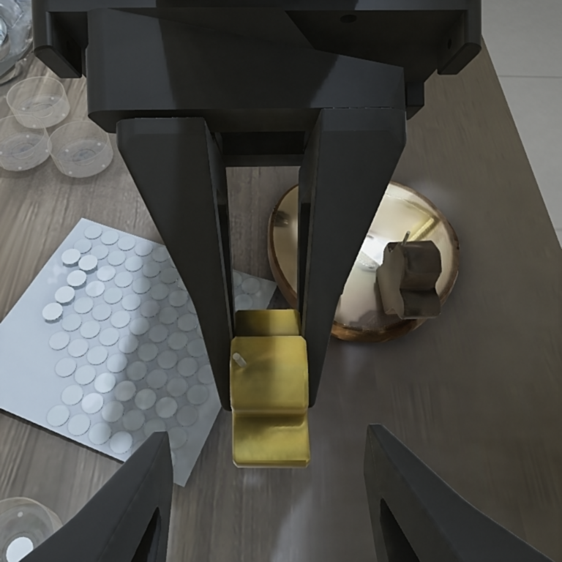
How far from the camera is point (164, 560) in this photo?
10.0 centimetres

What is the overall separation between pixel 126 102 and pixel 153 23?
1.8 centimetres

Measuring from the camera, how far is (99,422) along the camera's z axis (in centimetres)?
23.6

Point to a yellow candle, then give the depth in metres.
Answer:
(257, 424), 0.126 metres

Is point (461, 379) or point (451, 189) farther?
point (451, 189)

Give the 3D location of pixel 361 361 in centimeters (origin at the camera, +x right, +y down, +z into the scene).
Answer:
(4.1, 4.1, 26.0)

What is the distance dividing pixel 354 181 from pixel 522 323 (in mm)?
200

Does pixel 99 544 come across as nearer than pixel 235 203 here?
Yes

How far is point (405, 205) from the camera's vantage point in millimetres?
302

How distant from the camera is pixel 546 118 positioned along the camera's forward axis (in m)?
1.479

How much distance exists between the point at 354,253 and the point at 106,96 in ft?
0.215

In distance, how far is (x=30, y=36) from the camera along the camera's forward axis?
38.4 centimetres

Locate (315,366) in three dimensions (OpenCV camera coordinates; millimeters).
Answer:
(9, 23, 135)

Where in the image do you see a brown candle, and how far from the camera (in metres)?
(402, 263), 0.226 metres

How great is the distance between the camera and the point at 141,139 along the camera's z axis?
4.34 inches

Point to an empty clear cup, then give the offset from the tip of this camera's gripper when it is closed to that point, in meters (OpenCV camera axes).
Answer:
(95, 146), offset (-0.118, -0.124, 0.222)

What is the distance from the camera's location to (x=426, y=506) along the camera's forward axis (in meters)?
0.075

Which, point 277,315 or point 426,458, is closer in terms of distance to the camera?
point 277,315

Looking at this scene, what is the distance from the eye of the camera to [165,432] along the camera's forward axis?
0.105 metres

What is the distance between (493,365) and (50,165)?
29.0 centimetres
